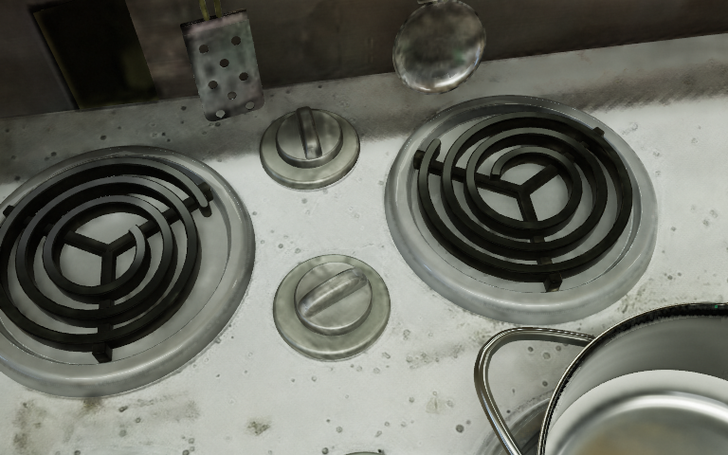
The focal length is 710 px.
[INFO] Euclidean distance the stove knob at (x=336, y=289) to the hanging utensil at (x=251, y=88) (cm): 9.8
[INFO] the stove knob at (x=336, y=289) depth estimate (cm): 31.0
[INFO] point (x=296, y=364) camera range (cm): 31.2
